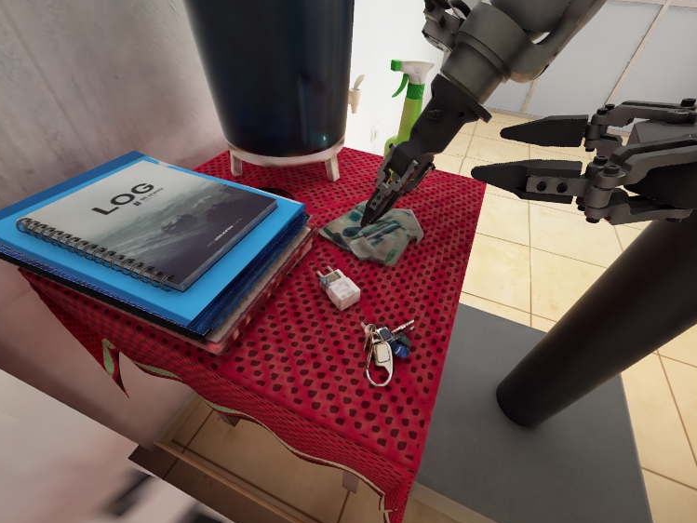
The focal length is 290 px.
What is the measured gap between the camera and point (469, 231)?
1.683ft

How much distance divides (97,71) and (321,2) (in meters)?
0.380

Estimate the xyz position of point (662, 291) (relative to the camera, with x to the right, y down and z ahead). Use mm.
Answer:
(431, 42, 381)

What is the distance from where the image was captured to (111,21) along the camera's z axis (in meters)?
0.498

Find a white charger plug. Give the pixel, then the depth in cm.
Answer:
(343, 300), 37.1 cm

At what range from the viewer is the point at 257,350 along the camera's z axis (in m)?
0.345

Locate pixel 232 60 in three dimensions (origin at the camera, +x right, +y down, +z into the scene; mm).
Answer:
(-163, -285, 434)

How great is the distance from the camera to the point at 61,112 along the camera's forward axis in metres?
0.476

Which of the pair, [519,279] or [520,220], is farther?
[520,220]

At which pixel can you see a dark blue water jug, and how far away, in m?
[274, 113], 0.480 m

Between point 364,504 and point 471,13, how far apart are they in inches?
42.28

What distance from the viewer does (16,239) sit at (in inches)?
13.88

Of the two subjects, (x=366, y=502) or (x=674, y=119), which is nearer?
(x=674, y=119)

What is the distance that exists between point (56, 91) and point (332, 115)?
1.344 feet

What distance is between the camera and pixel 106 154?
54.7cm

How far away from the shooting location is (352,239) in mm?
481

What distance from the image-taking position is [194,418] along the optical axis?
3.211ft

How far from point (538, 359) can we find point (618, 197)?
1.902 ft

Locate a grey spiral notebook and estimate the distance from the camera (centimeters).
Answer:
(125,208), 37.7 centimeters

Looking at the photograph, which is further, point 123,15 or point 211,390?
point 123,15
